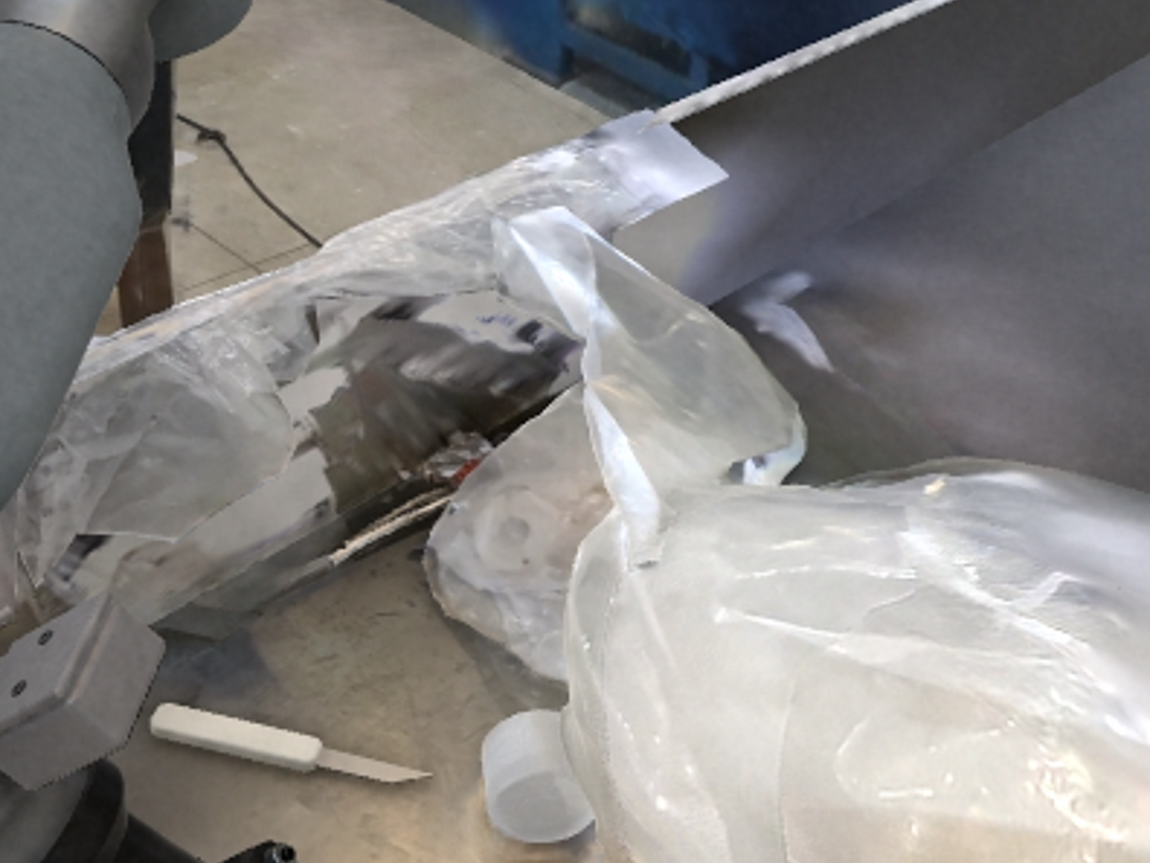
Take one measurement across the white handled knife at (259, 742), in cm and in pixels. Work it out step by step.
Physical size ≈ 13.8 cm
Endpoints: (151, 717), (412, 779)
Apparent size = √((412 − 151)² + (779 − 717)²) = 268 px
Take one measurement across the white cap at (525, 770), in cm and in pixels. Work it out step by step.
Physical size ≈ 6.4 cm
Endpoints: (507, 717), (550, 842)
Apparent size = √((550 − 507)² + (842 − 717)²) = 132 px
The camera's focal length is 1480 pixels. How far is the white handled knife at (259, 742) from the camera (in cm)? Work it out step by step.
Distance = focal length × physical size ÷ apparent size = 1480 × 13.8 ÷ 268 = 76.2 cm
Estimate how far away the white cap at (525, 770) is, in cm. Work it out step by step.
Distance = focal length × physical size ÷ apparent size = 1480 × 6.4 ÷ 132 = 71.8 cm
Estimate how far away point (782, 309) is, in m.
1.141
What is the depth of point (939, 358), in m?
1.104
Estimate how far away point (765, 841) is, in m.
0.590
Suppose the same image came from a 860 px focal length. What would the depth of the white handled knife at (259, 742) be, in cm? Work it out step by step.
Distance = focal length × physical size ÷ apparent size = 860 × 13.8 ÷ 268 = 44.3 cm
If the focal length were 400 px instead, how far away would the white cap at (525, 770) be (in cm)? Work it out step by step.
Distance = focal length × physical size ÷ apparent size = 400 × 6.4 ÷ 132 = 19.4 cm
